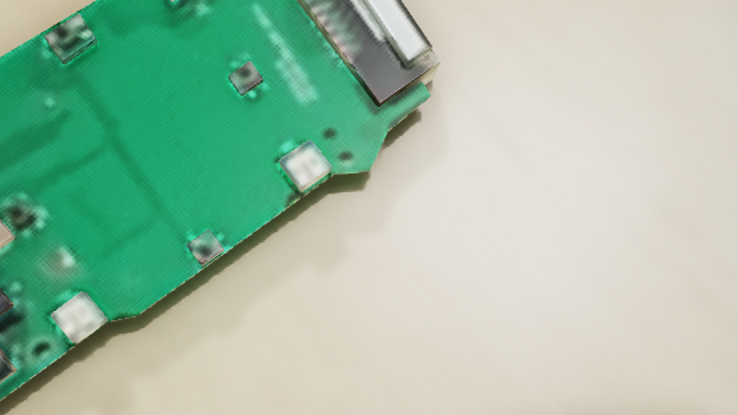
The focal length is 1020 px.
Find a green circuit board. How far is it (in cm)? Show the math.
Location: (218, 140)
Opposite edges: (43, 30), (197, 273)
Size in the image = sqrt((197 - 43)**2 + (273 - 30)**2) = 288 px
Actual size ~ 5.6 cm
Depth = focal length * actual size / size in the image = 1020 * 5.6 / 288 = 19.8 cm
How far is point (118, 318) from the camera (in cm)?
19.9
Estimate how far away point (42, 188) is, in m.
0.200
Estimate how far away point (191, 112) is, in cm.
20.3
